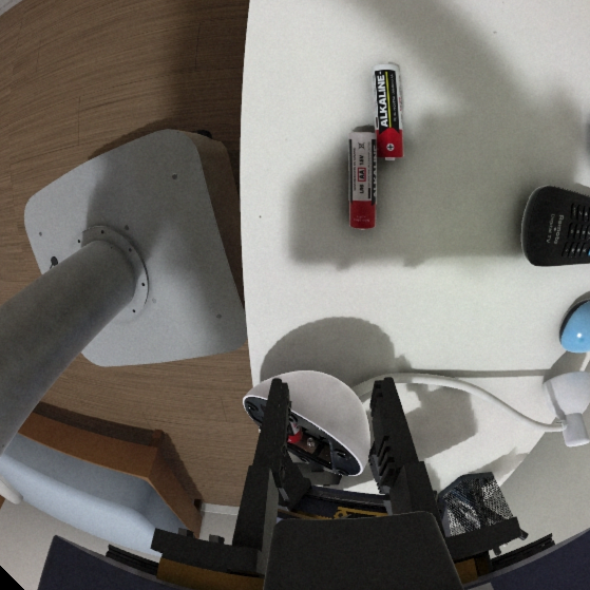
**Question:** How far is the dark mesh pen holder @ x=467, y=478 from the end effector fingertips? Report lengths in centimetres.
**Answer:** The dark mesh pen holder @ x=467, y=478 is 34.2 centimetres away.

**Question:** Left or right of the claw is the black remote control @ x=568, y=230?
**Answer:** It's right for the black remote control @ x=568, y=230.

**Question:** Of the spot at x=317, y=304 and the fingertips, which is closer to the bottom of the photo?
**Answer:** The fingertips are nearer the bottom of the photo than the spot at x=317, y=304.

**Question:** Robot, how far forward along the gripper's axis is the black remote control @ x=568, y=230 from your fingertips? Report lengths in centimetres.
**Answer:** Something like 6.8 centimetres.

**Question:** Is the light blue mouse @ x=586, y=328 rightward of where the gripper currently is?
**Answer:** Yes.

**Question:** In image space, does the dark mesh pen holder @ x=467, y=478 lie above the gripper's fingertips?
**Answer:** No.

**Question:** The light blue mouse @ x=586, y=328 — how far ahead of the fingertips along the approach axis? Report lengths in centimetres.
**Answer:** The light blue mouse @ x=586, y=328 is 6.1 centimetres ahead.

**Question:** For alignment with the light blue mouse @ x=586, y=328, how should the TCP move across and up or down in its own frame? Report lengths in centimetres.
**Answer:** In the gripper's own frame, pointing the fingers straight at the light blue mouse @ x=586, y=328 calls for a shift of 22.5 centimetres to the right and 3.4 centimetres down.

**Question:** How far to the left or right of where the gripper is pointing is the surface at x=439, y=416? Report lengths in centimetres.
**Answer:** 10.5 centimetres to the right, roughly.

